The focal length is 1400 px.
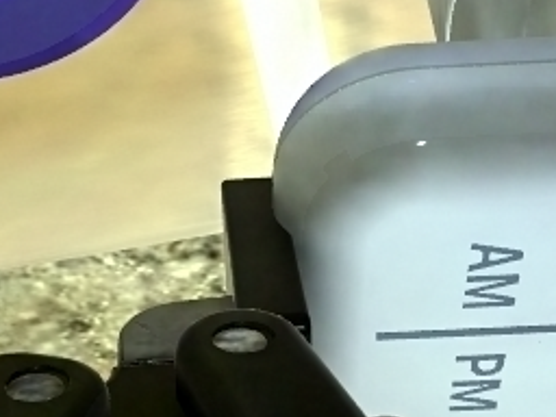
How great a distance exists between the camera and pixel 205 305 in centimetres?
14.4

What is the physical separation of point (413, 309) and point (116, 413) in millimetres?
42

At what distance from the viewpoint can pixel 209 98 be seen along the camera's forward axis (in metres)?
0.697

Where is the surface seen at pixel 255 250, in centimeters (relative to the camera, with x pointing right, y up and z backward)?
(-0.2, -0.4, -14.9)

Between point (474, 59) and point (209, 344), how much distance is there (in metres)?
0.044

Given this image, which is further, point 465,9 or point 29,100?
point 29,100

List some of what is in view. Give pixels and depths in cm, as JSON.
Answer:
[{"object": "pill box", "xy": [407, 190], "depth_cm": 14.3}]

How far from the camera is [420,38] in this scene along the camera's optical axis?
0.679 meters

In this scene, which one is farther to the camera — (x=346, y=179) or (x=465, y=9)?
(x=465, y=9)

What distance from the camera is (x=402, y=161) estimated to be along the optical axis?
142mm

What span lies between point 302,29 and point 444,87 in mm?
531

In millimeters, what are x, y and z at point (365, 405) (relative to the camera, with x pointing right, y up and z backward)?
(10, -23, -168)

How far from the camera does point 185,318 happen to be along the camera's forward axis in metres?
0.141

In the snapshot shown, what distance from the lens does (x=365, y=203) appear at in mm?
144

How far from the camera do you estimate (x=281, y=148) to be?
0.151m

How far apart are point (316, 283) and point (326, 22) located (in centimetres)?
52.2

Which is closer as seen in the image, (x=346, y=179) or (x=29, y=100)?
(x=346, y=179)

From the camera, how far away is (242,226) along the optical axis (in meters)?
0.155
